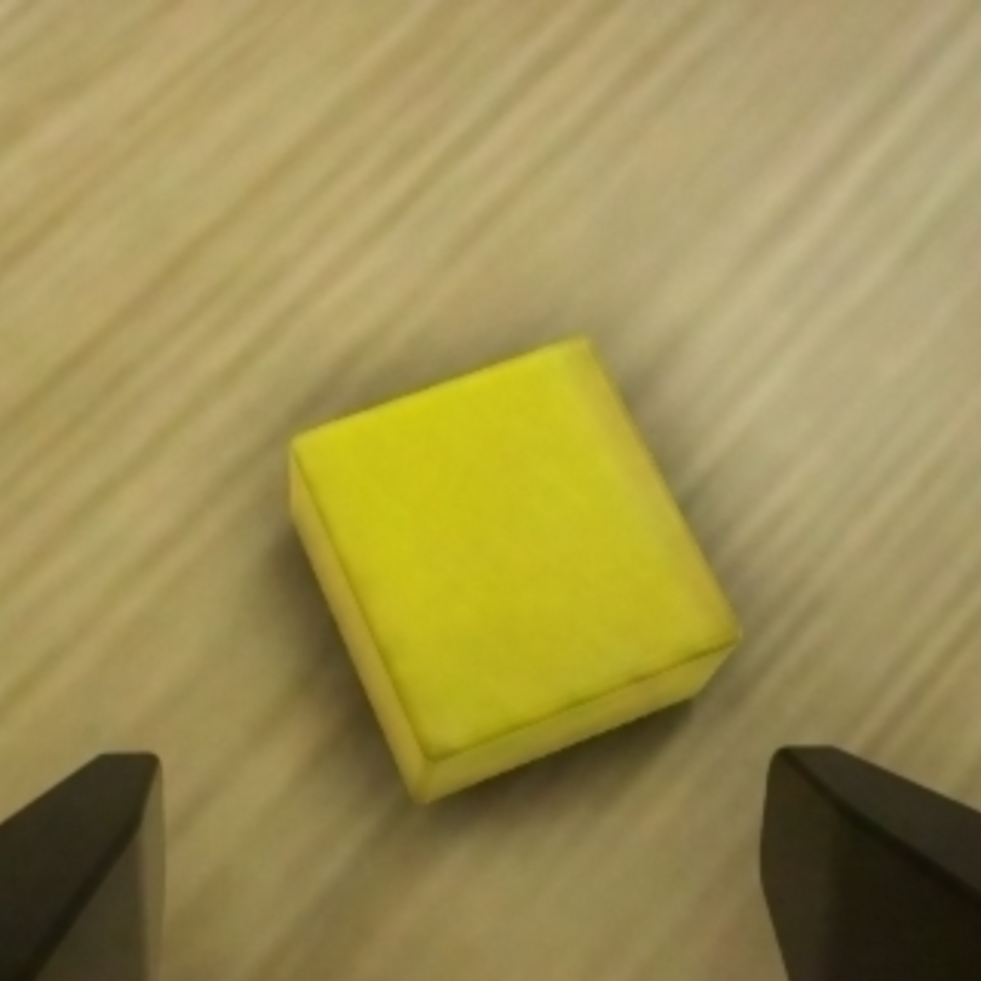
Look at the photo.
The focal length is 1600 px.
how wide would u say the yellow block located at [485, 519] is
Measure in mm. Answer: The breadth of the yellow block located at [485, 519] is about 32 millimeters.
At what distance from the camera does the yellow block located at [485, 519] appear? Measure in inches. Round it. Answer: The yellow block located at [485, 519] sits 5 inches from the camera.
